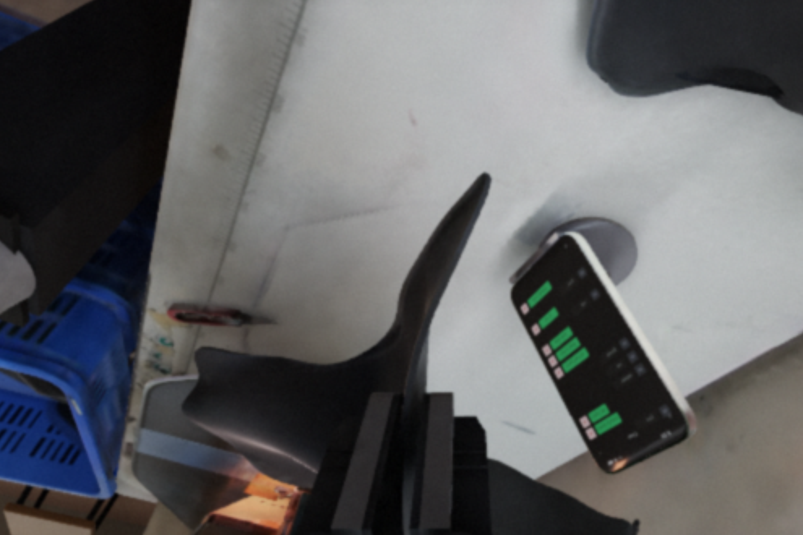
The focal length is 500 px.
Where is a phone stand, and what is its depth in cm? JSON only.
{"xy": [615, 242], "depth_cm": 39.3}
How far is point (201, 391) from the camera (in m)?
0.21
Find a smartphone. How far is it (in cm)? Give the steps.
Position in the image: (646, 417)
Endpoints: (545, 253), (653, 455)
Apparent span = √((653 - 545)² + (455 - 253)²) = 229 px
True span ≈ 15.5 cm
Depth = focal length × true span / apparent span = 500 × 15.5 / 229 = 33.8 cm
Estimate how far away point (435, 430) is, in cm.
10.0
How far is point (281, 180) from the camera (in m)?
0.38
